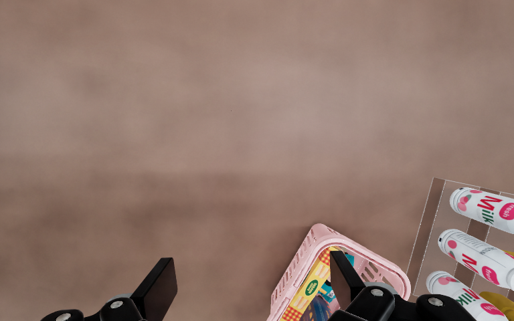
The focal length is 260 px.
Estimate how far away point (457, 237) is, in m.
0.540
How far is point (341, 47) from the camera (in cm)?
59.3
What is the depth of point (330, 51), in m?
0.594
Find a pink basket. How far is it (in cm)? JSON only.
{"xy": [278, 307], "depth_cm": 49.9}
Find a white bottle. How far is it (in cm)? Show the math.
Pixel: (474, 203)
Endpoints: (479, 221), (489, 192)
Apparent span = √((489 - 479)² + (221 - 192)²) = 31 px
True span ≈ 6.0 cm
Depth = focal length × true span / apparent span = 260 × 6.0 / 31 = 50.3 cm
